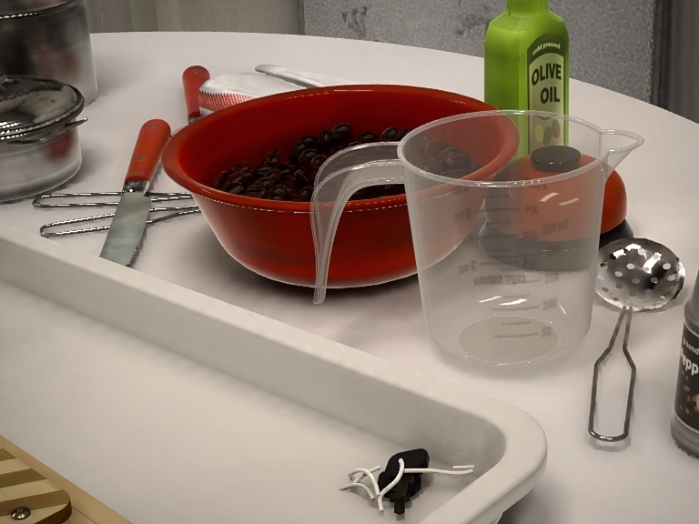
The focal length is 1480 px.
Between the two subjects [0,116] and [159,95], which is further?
[159,95]

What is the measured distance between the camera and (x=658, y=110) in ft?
2.80

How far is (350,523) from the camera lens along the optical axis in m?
0.49

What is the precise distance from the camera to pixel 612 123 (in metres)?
0.84

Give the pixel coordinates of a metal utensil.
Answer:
(81, 195)

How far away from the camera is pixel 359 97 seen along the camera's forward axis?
0.75 metres

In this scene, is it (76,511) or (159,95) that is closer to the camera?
(76,511)

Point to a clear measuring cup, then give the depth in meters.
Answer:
(494, 267), 0.554 meters

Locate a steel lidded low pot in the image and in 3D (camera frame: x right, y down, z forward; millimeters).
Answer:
[50, 157], at (-159, -55, 788)

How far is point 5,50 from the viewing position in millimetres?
883

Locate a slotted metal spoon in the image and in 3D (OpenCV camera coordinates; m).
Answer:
[663, 284], at (0.135, 0.010, 0.637)

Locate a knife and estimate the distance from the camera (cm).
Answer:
[158,136], 83.4 cm

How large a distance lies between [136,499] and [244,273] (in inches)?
7.67

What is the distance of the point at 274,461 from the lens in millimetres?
526

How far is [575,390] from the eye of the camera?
1.869 feet

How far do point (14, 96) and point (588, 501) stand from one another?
42.0cm

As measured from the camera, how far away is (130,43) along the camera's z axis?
1.05 meters

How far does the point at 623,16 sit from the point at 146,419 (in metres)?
1.22

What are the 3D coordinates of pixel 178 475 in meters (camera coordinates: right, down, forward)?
(-0.060, 0.075, 0.521)

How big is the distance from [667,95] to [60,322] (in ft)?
3.85

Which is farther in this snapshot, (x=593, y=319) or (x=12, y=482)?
(x=593, y=319)

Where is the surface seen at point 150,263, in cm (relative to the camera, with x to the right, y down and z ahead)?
(-9.4, 0.1, 70.3)
